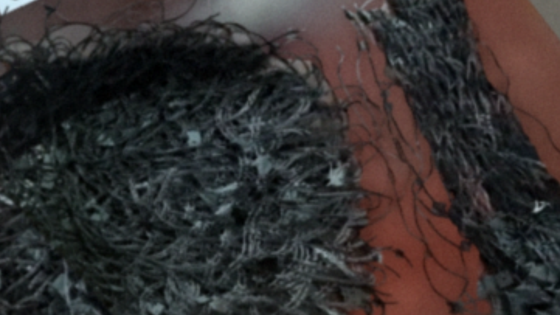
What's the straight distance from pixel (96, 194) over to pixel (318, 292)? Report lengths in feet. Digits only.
0.6
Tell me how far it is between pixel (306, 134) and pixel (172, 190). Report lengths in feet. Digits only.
0.4
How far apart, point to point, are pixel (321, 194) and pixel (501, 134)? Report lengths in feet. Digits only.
0.5
